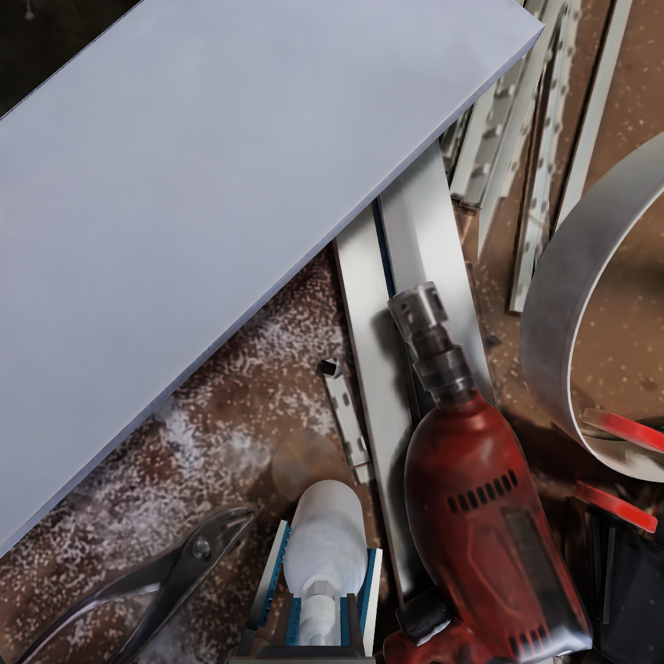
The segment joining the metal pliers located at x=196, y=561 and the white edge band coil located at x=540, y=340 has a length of twenty-eight centimetres.
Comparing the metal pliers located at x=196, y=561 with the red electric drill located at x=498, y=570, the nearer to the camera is the red electric drill.
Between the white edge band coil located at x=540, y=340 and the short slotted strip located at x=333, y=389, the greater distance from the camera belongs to the short slotted strip.
